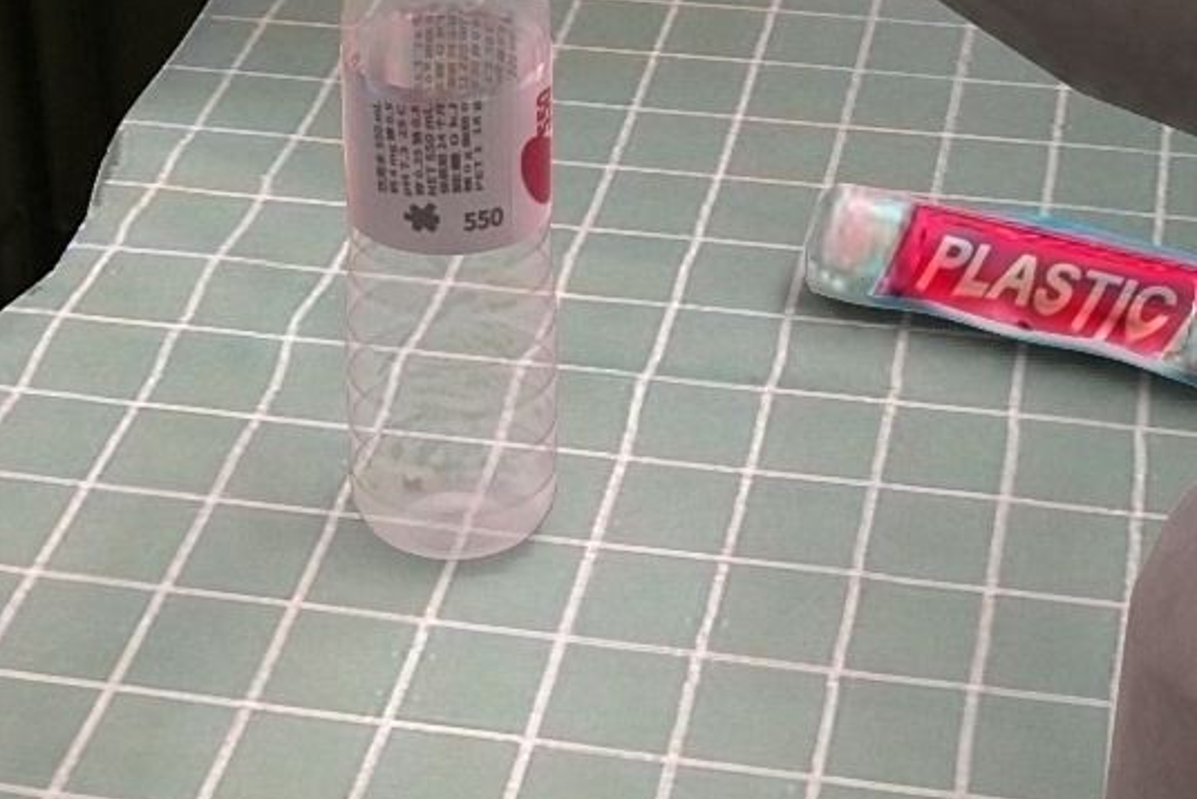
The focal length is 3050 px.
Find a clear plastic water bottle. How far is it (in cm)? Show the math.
Position in the image: (473, 406)
Opposite edges: (346, 258), (552, 255)
Size in the image = sqrt((552 - 346)**2 + (258 - 255)**2) = 206 px
Physical size ~ 5.6 cm
Distance = focal length * physical size / size in the image = 3050 * 5.6 / 206 = 82.9 cm
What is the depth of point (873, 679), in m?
0.824
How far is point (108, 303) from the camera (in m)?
1.002
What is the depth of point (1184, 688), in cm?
43.7
